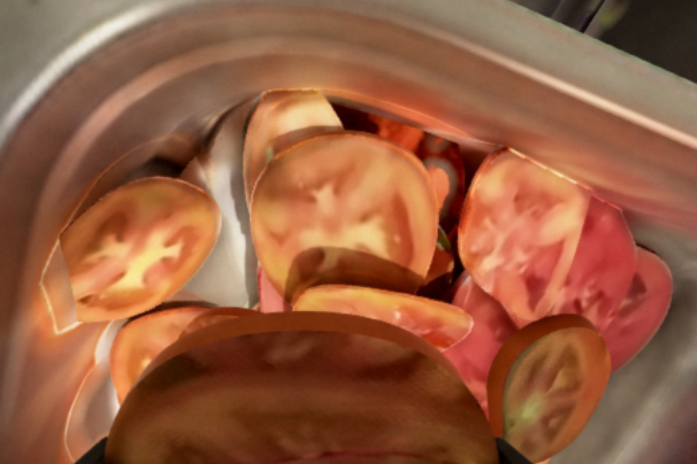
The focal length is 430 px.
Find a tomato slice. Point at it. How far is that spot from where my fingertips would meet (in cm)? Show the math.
Where the fingertips would meet: at (302, 455), depth ≈ 9.3 cm
Tomato slice: at (113, 267), depth ≈ 16.0 cm
Ahead = object depth - fingertip depth = 16.0 - 9.3 = 6.7 cm
Right of the fingertips ≈ -7.0 cm
Down from the fingertips ≈ -3.8 cm
Distance = √(ahead² + right² + down²) = √(6.7² + (-7.0)² + (-3.8)²) = 10.4 cm
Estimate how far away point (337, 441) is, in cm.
7.9
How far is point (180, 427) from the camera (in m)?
0.078
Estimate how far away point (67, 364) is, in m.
0.175
